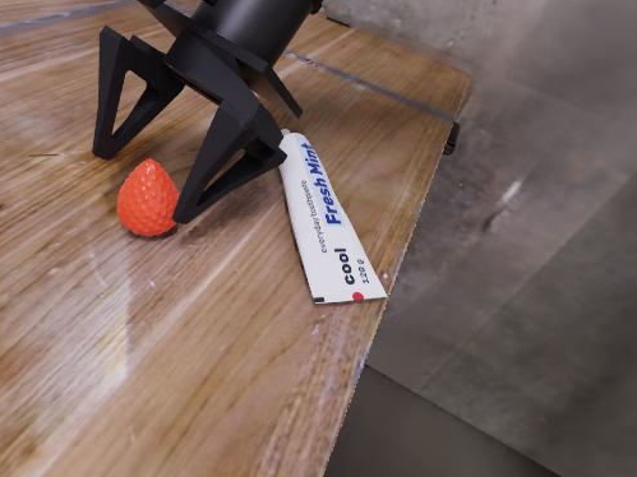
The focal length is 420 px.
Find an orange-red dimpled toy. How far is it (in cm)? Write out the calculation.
Position in the image: (158, 202)
Opposite edges: (127, 178), (170, 228)
Size in the image = √((170 − 127)² + (228 − 178)²) = 66 px
True size ≈ 4.2 cm
Depth = focal length × true size ÷ size in the image = 420 × 4.2 ÷ 66 = 26.7 cm
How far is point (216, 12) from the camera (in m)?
0.232
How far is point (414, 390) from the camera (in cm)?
119.3
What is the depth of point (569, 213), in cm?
75.2
